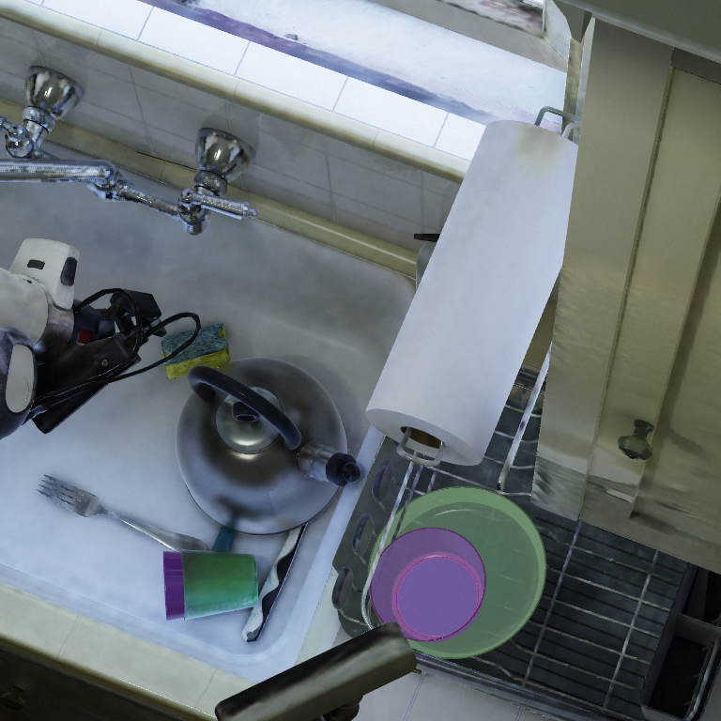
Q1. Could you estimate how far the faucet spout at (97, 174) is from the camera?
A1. 9.6 feet

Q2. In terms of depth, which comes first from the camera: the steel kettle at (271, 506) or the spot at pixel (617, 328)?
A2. the spot at pixel (617, 328)

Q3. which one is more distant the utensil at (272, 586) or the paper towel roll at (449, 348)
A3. the utensil

